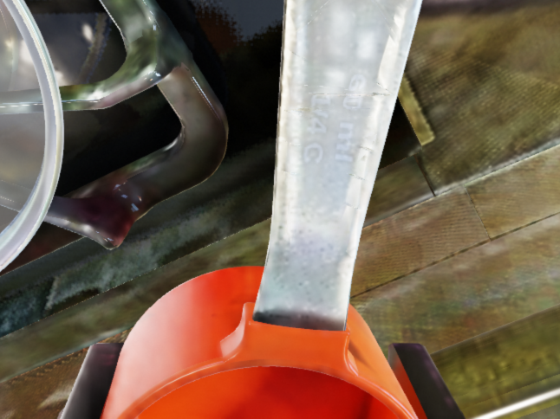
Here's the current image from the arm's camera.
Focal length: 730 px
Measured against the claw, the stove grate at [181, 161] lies left.
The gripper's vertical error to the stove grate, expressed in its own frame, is 0.6 cm up.
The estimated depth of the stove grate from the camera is 30.4 cm.
